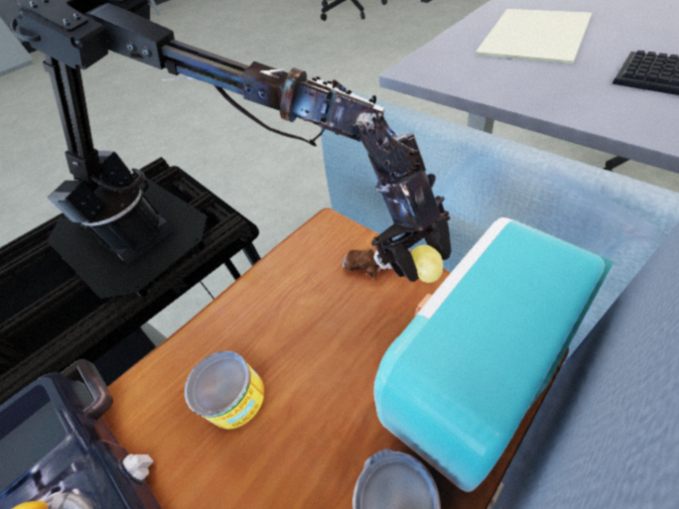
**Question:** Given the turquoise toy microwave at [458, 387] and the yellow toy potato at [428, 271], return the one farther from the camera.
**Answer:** the yellow toy potato

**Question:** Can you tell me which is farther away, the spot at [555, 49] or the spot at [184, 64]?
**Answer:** the spot at [555, 49]

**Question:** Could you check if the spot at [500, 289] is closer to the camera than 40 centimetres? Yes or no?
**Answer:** yes

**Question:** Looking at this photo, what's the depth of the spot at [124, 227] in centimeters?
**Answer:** around 55.5 centimetres

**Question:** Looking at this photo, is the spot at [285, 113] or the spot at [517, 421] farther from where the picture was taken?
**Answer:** the spot at [285, 113]

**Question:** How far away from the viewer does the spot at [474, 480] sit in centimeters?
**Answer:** around 25.5 centimetres

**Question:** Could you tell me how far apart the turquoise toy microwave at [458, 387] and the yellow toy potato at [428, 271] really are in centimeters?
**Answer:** around 15.5 centimetres

